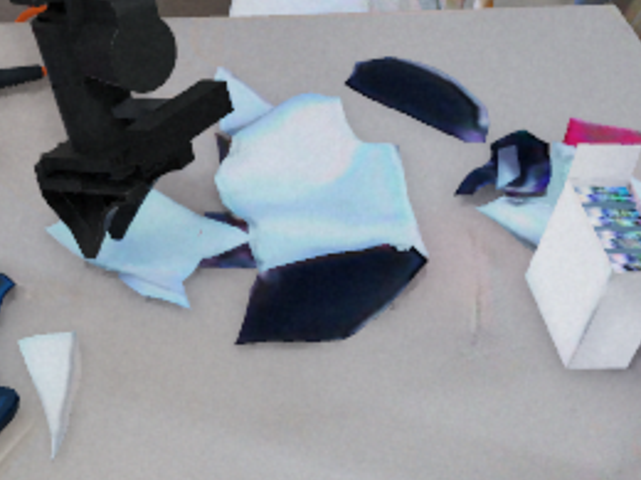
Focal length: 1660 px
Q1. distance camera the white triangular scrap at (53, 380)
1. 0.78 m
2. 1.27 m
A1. 2.

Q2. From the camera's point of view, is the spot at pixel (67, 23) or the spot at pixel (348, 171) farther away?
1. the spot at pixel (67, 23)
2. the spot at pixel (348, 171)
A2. 2.

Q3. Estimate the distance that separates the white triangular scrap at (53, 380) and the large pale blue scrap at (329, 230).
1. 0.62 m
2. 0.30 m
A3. 2.

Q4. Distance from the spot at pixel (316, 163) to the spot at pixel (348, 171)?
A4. 0.03 m

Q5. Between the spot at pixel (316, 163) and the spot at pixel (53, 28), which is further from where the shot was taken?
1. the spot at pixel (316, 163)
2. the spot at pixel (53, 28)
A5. 1.

